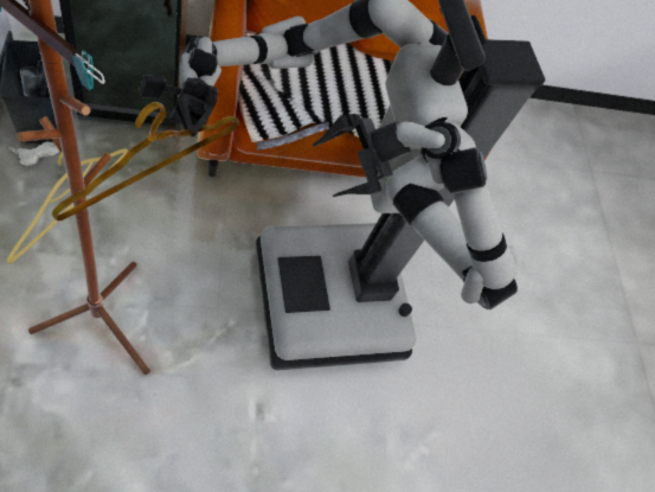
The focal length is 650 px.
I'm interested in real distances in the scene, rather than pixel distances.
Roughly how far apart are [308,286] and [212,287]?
0.365 metres

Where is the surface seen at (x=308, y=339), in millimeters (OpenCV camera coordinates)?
(-61, 295, 2041)

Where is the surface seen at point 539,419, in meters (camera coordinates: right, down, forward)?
(0.734, 0.601, 2.303)

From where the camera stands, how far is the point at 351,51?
7.854ft

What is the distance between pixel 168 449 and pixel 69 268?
0.705 m

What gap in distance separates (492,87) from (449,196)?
0.404 metres

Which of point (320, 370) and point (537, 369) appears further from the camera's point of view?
point (537, 369)

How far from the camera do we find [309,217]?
8.157 ft

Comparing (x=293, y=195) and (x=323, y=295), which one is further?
(x=293, y=195)

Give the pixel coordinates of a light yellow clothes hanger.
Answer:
(55, 222)

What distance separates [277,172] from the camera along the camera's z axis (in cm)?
255.4

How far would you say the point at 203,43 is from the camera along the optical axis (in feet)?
4.390

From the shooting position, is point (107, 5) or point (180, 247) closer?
point (107, 5)

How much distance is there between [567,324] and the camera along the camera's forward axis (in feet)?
8.271

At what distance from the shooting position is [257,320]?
2233 millimetres

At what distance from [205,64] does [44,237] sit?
1199 millimetres

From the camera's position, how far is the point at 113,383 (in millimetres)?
2016

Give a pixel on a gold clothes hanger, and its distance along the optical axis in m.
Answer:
(162, 109), 1.101 m

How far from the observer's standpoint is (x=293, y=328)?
2.046 metres
